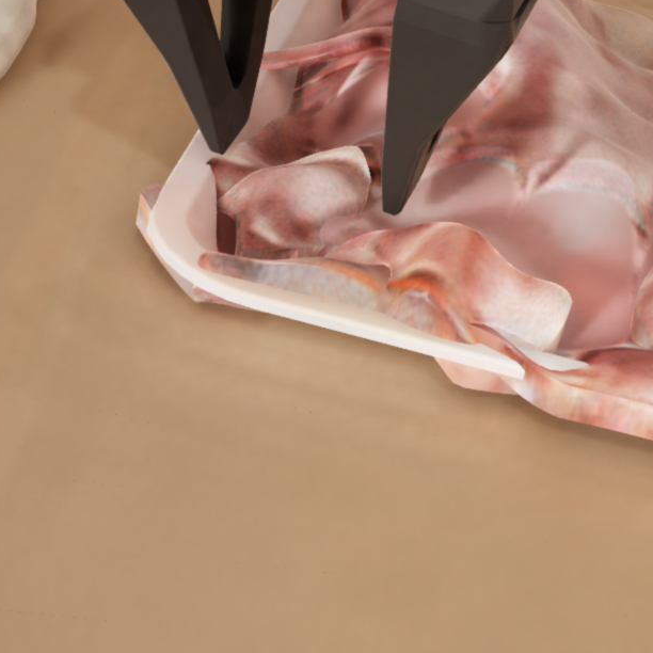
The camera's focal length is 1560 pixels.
The range from the camera to the white tray at (181,209) is thirty-three centimetres.
For the spot at pixel (280,136) versus the spot at pixel (208,95), closer to the camera is the spot at pixel (208,95).
Looking at the spot at pixel (226,296) and the spot at pixel (518,27), the one further back is the spot at pixel (226,296).
Out of the spot at pixel (636,165) and the spot at pixel (324,309), closest to the camera is the spot at pixel (324,309).
The depth of the spot at pixel (401,112) is twenty-nine centimetres.
distance from the white tray at (181,209) to the spot at pixel (401,112) is roughly six centimetres
